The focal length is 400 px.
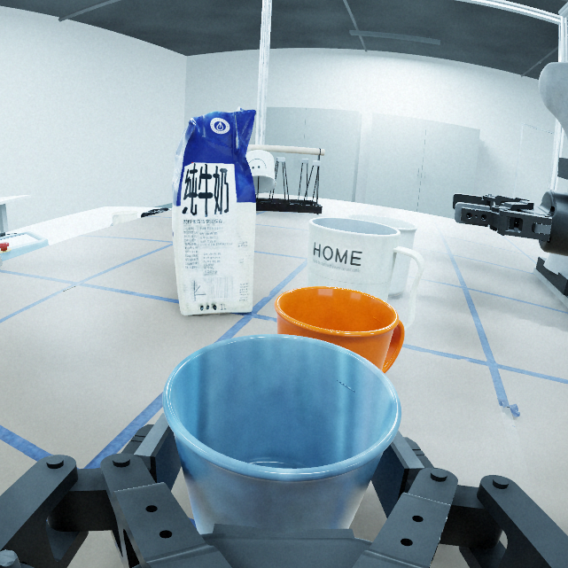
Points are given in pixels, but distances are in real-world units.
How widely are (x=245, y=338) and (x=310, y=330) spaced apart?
6.2cm

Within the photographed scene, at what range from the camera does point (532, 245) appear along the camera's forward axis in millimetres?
1104

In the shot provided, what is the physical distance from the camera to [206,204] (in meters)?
0.35

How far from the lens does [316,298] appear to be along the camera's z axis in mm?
273

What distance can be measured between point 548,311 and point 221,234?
469 mm

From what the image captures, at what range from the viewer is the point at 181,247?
35.4 cm

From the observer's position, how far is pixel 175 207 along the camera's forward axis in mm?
345

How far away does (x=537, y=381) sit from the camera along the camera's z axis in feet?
0.98

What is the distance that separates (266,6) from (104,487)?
1.74 m

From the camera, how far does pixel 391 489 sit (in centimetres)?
11.0

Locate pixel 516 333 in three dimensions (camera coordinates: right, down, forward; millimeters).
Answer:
(268, 48, 400)

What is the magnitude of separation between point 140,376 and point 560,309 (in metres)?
0.58

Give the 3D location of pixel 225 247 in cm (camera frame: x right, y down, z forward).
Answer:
(-5.3, -3.4, 36.1)

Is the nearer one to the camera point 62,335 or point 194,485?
point 194,485

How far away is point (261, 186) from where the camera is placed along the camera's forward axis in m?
1.09

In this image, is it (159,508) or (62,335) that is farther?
(62,335)

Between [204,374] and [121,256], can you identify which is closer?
[204,374]
